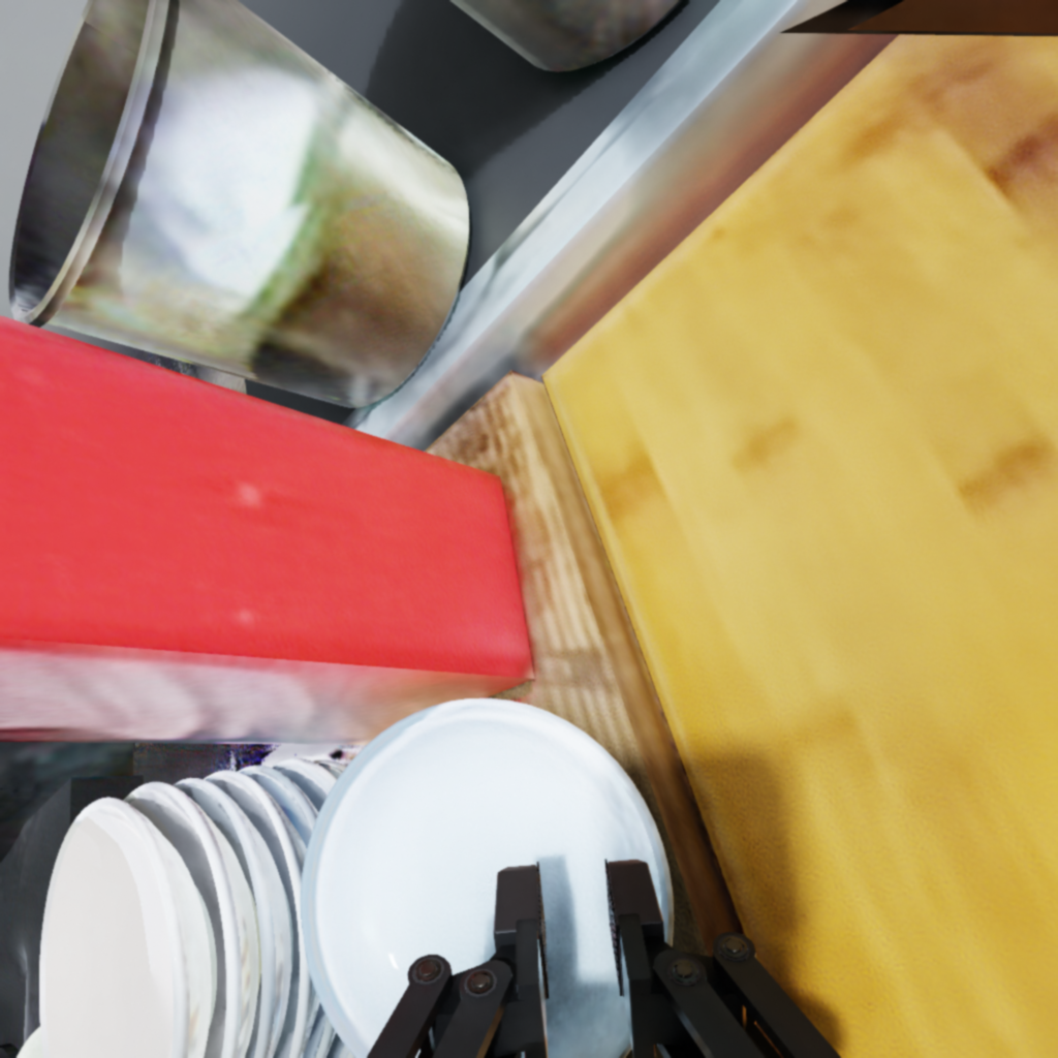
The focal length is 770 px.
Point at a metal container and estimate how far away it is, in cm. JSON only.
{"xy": [256, 252], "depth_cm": 23.1}
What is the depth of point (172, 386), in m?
0.182
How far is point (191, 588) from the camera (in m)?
0.166
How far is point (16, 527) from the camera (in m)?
0.145
